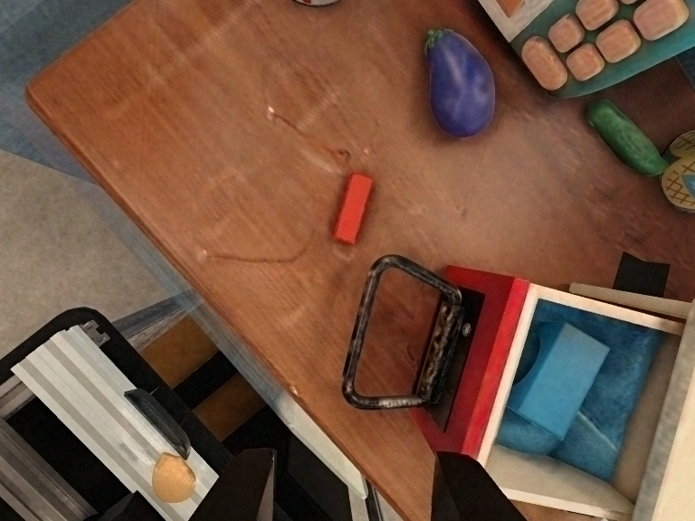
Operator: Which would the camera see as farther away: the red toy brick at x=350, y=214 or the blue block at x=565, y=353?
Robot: It's the red toy brick.
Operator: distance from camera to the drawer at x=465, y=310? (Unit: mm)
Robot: Close to 207 mm.
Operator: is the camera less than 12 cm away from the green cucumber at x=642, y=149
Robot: No
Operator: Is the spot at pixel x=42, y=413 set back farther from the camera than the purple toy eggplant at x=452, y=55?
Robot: Yes
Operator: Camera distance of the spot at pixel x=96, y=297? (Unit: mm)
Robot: Looks like 862 mm.
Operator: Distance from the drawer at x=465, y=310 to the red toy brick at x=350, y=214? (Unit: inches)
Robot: About 3.9 in apart.
